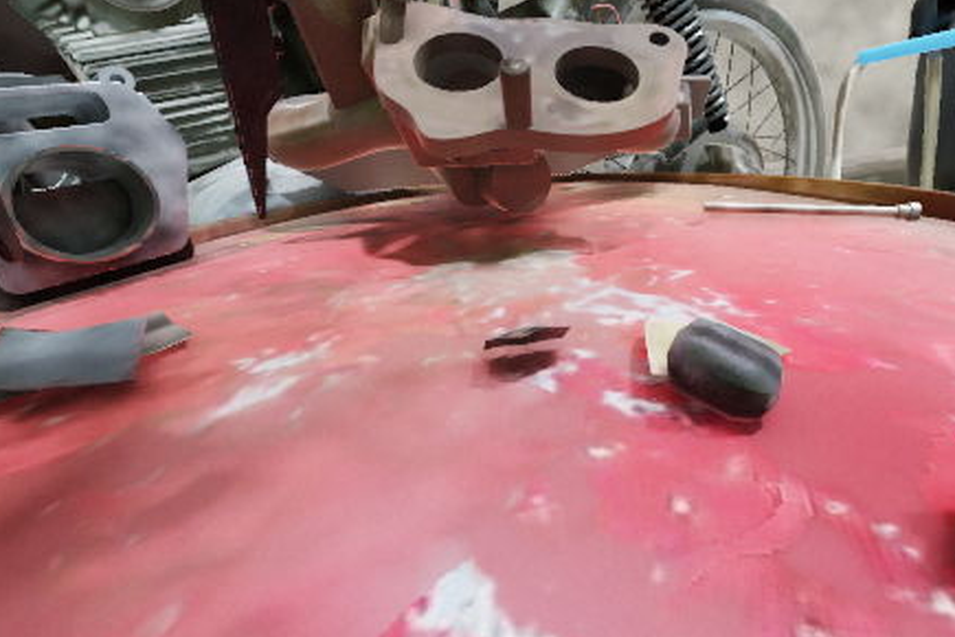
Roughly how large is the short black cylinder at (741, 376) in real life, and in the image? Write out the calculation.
True size ≈ 2.6 cm
Edge pixels: (672, 342), (779, 396)
Size in pixels = √((779 - 672)² + (396 - 342)²) = 120 px
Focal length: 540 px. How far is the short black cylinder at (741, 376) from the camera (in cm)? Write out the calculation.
Depth = focal length × true size / size in pixels = 540 × 2.6 / 120 = 11.7 cm
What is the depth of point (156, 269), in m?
0.300
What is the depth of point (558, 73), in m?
0.247
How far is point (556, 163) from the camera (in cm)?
45.6
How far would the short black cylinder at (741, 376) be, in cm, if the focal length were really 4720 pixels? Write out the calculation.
Depth = focal length × true size / size in pixels = 4720 × 2.6 / 120 = 102.3 cm
